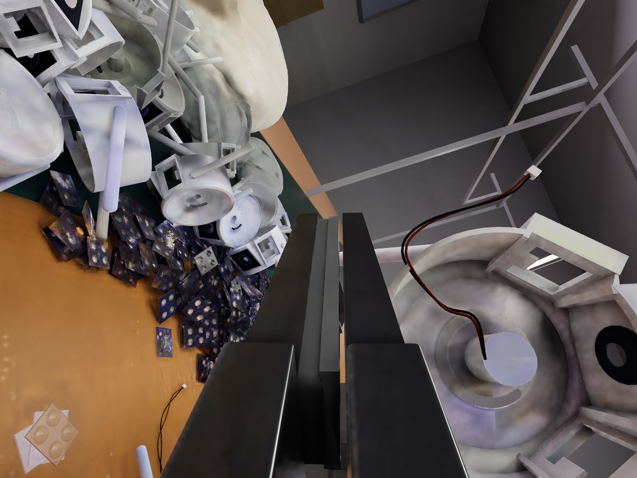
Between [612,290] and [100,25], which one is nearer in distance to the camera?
[612,290]

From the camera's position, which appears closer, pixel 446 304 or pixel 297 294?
pixel 297 294

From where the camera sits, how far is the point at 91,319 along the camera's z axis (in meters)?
0.34

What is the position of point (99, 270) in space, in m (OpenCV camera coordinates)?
(-0.226, 0.032, 0.370)

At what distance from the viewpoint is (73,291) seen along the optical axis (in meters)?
0.33

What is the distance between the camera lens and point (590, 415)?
14.5 centimetres

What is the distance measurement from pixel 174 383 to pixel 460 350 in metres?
0.38

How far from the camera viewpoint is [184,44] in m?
0.50

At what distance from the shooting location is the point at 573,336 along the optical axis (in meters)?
0.16

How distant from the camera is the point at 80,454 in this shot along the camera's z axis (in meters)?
0.29

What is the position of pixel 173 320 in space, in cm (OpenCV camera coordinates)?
(-18.8, 10.7, 46.7)

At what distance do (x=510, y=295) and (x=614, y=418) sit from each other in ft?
0.19

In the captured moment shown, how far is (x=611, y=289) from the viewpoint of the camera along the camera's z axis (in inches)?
4.98

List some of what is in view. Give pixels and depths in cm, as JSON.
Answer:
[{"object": "housing", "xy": [196, 174], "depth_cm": 45.1}, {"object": "dark panel", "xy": [119, 218], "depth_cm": 40.5}]

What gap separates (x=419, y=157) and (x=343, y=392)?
5.794 feet

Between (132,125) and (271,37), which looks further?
(271,37)

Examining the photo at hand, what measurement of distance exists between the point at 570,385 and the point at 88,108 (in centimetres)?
38.1

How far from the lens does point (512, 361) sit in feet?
0.42
